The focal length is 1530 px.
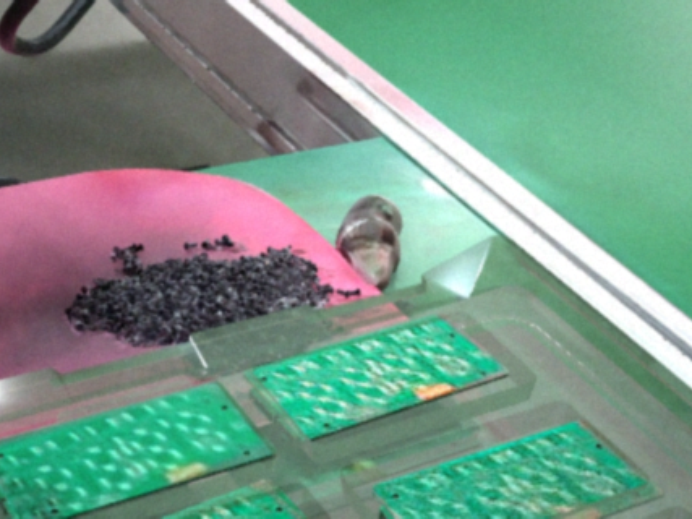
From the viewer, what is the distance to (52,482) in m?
0.523

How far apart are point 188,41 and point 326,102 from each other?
0.750 ft

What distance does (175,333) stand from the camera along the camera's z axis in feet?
2.306

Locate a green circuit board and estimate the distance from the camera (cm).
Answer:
(93, 453), 53.7 cm

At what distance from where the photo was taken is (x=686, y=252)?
2.749 ft

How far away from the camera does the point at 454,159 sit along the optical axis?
0.900m

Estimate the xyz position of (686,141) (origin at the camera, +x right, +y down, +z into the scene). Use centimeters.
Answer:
(21.3, -7.4, 95.9)

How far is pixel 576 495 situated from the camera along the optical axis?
21.05 inches

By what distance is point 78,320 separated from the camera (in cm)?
71.4

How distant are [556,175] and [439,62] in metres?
0.168

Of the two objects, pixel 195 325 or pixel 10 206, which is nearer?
pixel 195 325

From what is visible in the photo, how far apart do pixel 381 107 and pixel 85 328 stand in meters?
0.321

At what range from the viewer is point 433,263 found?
80.1 cm

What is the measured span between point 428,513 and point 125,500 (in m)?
0.103

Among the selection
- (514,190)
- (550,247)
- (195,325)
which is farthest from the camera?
(514,190)

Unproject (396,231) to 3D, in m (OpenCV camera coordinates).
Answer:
(0.026, -0.015, 0.798)

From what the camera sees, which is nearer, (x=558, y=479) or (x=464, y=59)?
(x=558, y=479)

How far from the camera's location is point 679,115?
99.2 centimetres
